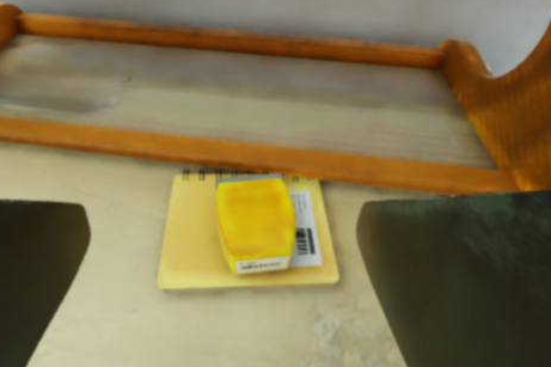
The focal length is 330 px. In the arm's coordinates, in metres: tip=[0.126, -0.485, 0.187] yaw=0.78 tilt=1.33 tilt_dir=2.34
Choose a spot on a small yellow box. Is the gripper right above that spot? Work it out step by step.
Small yellow box: at (242, 226)
Going straight down, the gripper lands at: (226, 340)
Offset right in the picture ≈ 0.008 m
Offset up in the picture ≈ 0.048 m
Picture right, in the arm's axes = (cos(yaw), sin(yaw)) = (cos(0.78), sin(0.78)) = (0.711, 0.703)
Picture up, in the arm's axes = (-sin(yaw), cos(yaw)) = (-0.703, 0.711)
Move = offset right × picture right + offset up × picture up = 0.008 × (0.711, 0.703) + 0.048 × (-0.703, 0.711) = (-0.028, 0.040) m
Goal = tip + move = (0.126, -0.485) + (-0.028, 0.040) = (0.098, -0.445) m
Length of the move = √((-0.028)² + 0.040²) = 0.049 m
Lined up (within 0.02 m)? 0.049 ≥ 0.02, so no
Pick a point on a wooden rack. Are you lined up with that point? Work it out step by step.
Wooden rack: at (6, 80)
Going straight down, the gripper lands at: (226, 340)
Offset right in the picture ≈ -0.209 m
Offset up in the picture ≈ 0.211 m
Picture right, in the arm's axes = (cos(yaw), sin(yaw)) = (cos(0.78), sin(0.78)) = (0.711, 0.703)
Picture up, in the arm's axes = (-sin(yaw), cos(yaw)) = (-0.703, 0.711)
Move = offset right × picture right + offset up × picture up = -0.209 × (0.711, 0.703) + 0.211 × (-0.703, 0.711) = (-0.297, 0.003) m
Goal = tip + move = (0.126, -0.485) + (-0.297, 0.003) = (-0.171, -0.482) m
Length of the move = √((-0.297)² + 0.003²) = 0.297 m
Lined up (within 0.02 m)? 0.297 ≥ 0.02, so no
